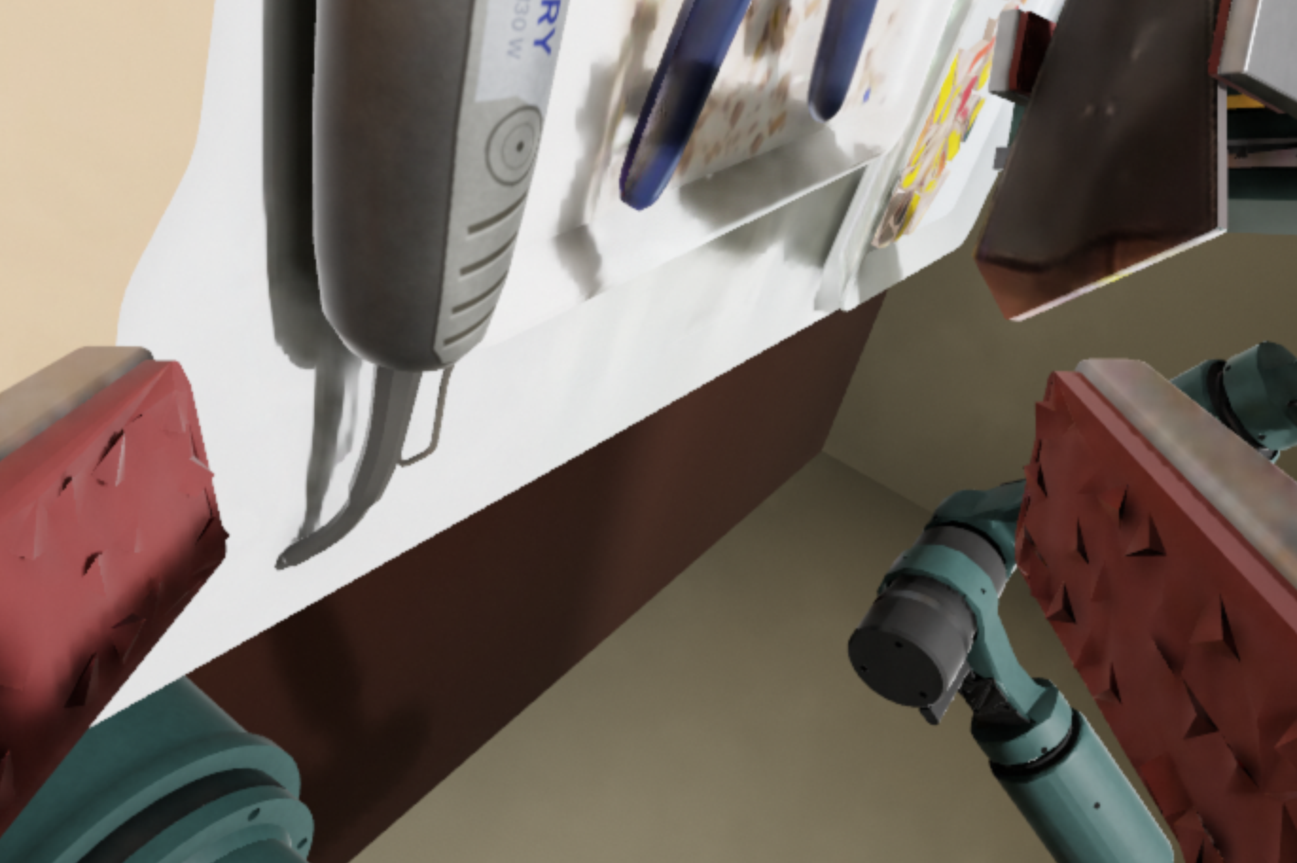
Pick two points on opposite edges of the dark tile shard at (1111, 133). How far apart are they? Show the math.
Actual size ≈ 4.6 cm
Edge pixels: (1017, 133), (1226, 133)
Apparent size = 1226 − 1017 = 209 px
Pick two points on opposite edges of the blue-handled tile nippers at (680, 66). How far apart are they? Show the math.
Actual size ≈ 1.7 cm
Edge pixels: (660, 57), (714, 81)
Apparent size = √((714 − 660)² + (81 − 57)²) = 59 px
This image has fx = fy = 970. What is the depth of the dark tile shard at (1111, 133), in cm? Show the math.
Distance from the camera = focal length × actual size ÷ apparent size = 970 × 4.6 ÷ 209 = 21.3 cm
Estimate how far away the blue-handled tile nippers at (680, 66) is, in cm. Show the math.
Distance from the camera = focal length × actual size ÷ apparent size = 970 × 1.7 ÷ 59 = 27.9 cm
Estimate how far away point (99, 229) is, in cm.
17.4
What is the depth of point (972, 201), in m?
0.725
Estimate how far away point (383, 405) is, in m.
0.237
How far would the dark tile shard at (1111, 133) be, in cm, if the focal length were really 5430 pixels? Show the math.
Distance from the camera = focal length × actual size ÷ apparent size = 5430 × 4.6 ÷ 209 = 119.5 cm
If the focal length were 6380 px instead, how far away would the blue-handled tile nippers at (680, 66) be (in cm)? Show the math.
Distance from the camera = focal length × actual size ÷ apparent size = 6380 × 1.7 ÷ 59 = 183.8 cm
